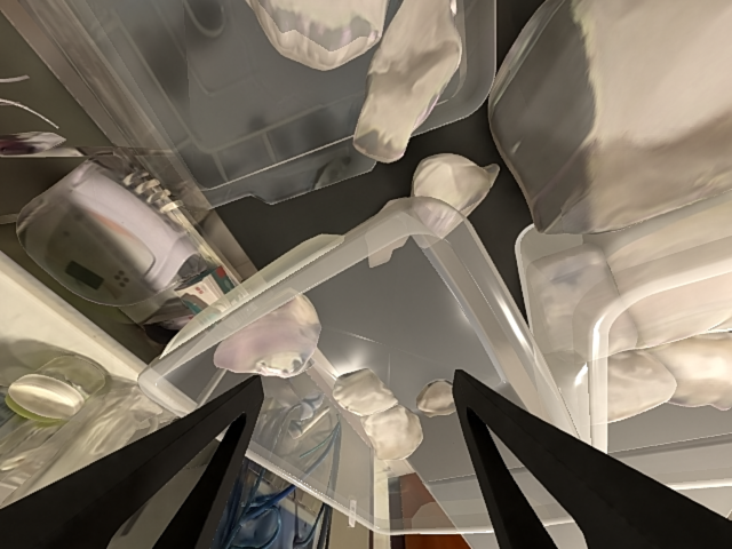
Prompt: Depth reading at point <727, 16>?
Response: Looks like 104mm.

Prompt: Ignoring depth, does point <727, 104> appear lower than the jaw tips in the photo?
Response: No.

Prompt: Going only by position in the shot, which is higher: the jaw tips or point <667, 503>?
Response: In the shot, the jaw tips appear higher than point <667, 503>.

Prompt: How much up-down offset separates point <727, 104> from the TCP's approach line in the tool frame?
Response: Jog 130mm up.

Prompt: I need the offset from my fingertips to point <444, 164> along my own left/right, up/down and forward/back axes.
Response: Estimate: 63mm right, 106mm up and 108mm forward.

